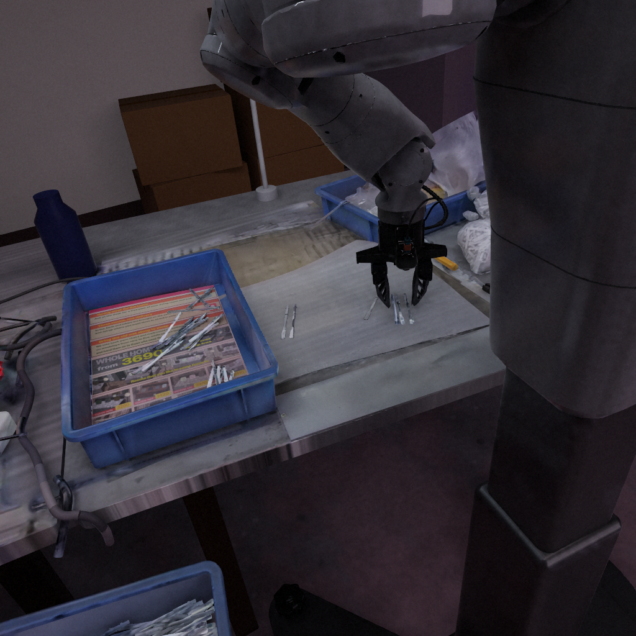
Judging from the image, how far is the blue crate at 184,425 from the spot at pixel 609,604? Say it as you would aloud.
Nine hundred thirty-nine millimetres.
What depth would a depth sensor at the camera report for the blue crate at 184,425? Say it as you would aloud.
Six hundred eighty-four millimetres.
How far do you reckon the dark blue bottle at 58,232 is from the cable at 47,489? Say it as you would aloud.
Six hundred fourteen millimetres.
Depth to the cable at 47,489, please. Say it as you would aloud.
Six hundred nineteen millimetres.
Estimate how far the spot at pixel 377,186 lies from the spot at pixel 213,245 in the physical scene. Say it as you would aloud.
Five hundred sixty-five millimetres.
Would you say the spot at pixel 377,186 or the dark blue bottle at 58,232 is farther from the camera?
The dark blue bottle at 58,232.
